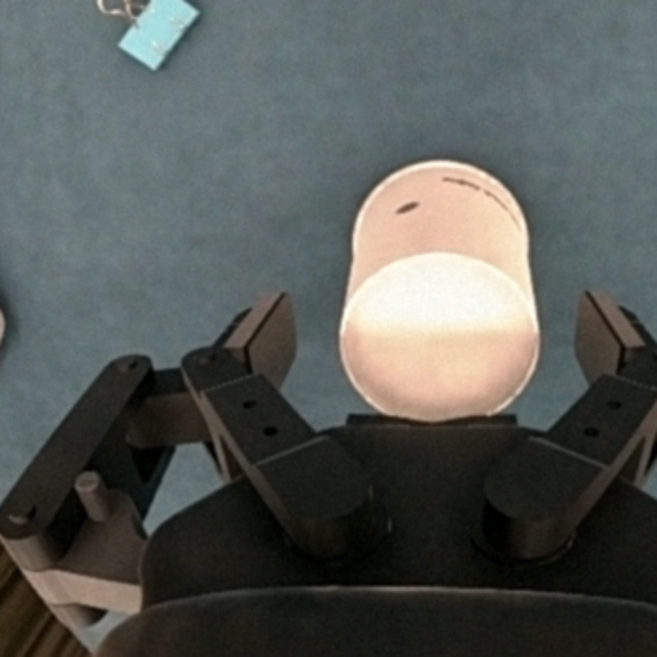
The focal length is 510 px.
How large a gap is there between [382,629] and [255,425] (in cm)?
5.6

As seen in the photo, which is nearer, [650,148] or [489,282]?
[489,282]

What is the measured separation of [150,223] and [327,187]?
0.297 ft

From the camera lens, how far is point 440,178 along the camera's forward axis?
0.176 meters

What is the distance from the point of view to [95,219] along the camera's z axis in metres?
0.240

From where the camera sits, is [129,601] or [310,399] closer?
[129,601]

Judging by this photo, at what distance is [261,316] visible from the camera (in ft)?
0.444

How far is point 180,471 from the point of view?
0.306 m

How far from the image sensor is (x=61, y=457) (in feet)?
0.274

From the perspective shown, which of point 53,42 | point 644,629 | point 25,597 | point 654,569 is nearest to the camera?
point 644,629

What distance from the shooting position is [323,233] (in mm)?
217

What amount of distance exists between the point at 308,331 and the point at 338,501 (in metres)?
0.180

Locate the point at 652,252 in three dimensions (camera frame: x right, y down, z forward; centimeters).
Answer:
(14.1, -3.0, 18.9)

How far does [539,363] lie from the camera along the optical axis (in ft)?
0.736

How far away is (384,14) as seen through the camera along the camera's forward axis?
171mm

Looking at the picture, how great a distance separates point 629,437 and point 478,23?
0.167m

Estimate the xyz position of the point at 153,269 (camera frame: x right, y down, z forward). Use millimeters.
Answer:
(-87, -27, 244)
